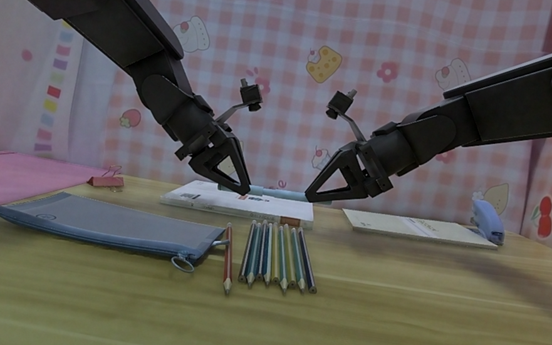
distance from camera to the red pencil at (229, 230), in cm? Answer: about 40.9 centimeters
Which is more close to camera, the cream notebook at (378, 221) or the spot at pixel (366, 340)? Answer: the spot at pixel (366, 340)
Determine the distance from the light blue stapler at (484, 208) to the blue pen pouch at (98, 221). Use cm. Answer: about 57.8 centimeters
The blue pen pouch at (98, 221) closer than 20 centimeters to the lens? (Y/N) Answer: N
Which is more close to camera, the light blue stapler at (484, 208) or the dark blue striped pencil at (313, 290)? Answer: the dark blue striped pencil
what depth is the black striped pencil at (250, 242) at
Use cm. Answer: about 37.8 centimeters
If I'm looking through this camera, how far away is the spot at pixel (518, 302), in cm? Answer: about 33.4 centimeters
For this image, determine the depth of the spot at pixel (392, 124). Use cm. Answer: about 44.5 centimeters
